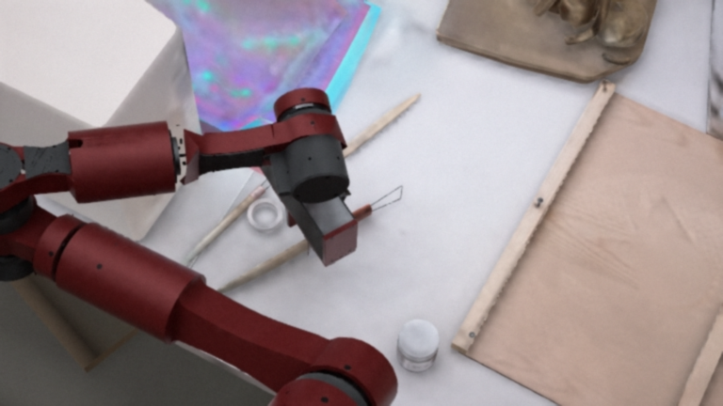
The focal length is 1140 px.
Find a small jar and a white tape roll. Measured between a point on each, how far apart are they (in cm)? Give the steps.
Small jar: pixel (422, 367), depth ≈ 136.7 cm
White tape roll: pixel (259, 202), depth ≈ 147.0 cm
Difference in the image plane ≈ 28.5 cm
Depth difference = 147.0 - 136.7 = 10.3 cm
Straight-line distance = √(difference in the image plane² + depth difference²) = √(28.5² + 10.3²) = 30.3 cm
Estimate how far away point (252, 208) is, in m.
1.466
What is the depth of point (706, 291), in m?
1.437
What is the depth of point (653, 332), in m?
1.410
